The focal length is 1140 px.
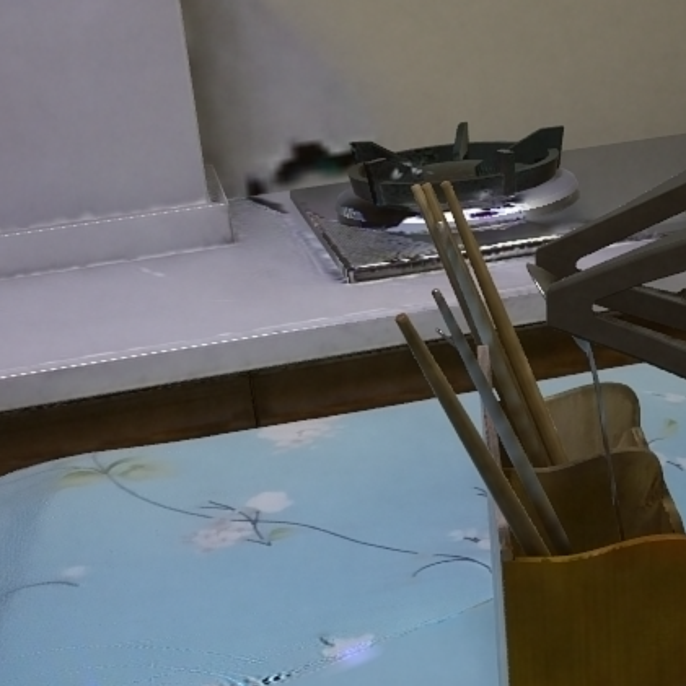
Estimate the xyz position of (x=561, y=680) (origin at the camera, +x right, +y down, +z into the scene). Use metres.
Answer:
(0.078, 0.120, 0.404)

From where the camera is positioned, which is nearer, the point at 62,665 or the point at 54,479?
the point at 62,665

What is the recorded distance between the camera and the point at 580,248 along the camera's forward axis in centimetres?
41.3

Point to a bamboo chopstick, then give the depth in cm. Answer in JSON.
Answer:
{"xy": [543, 424], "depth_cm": 48.5}

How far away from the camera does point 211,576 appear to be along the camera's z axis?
0.670 m

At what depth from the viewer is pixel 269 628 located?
0.612 meters

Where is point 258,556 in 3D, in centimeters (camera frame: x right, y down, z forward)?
(-5.0, 12.8, 68.8)

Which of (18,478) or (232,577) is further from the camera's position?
(18,478)

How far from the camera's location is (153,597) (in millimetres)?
650

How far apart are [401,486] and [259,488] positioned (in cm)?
9.7

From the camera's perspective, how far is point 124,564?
0.687 metres

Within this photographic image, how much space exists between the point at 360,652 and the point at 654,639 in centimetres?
21.9

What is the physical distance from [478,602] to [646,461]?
0.642 feet

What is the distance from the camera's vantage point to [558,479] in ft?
1.494

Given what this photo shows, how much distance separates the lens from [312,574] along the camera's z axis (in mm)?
662

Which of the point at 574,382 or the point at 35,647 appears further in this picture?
the point at 574,382

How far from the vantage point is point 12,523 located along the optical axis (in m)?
0.765

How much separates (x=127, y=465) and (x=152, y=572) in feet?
0.545
